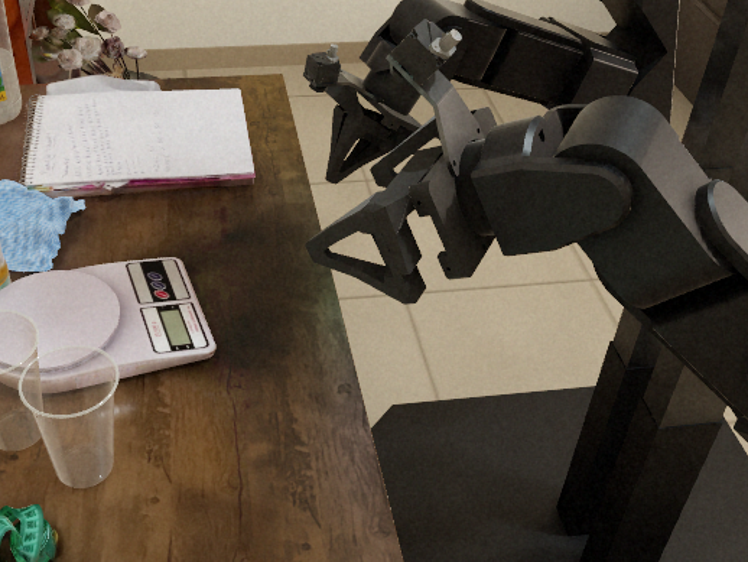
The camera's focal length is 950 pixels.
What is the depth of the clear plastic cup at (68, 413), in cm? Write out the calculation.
Real span ≈ 12.4 cm
Opposite edges: (68, 345), (68, 485)
Span in pixels = 485 − 345 = 140 px
Distance = focal length × real span / span in pixels = 950 × 12.4 / 140 = 84.1 cm
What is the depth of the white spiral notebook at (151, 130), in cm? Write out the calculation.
Real span ≈ 28.3 cm
Opposite edges: (24, 139), (246, 124)
Span in pixels = √((246 − 24)² + (139 − 124)²) = 223 px
Distance = focal length × real span / span in pixels = 950 × 28.3 / 223 = 120.6 cm
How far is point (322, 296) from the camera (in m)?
1.029
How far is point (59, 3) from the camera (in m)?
1.753
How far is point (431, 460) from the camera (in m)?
1.482
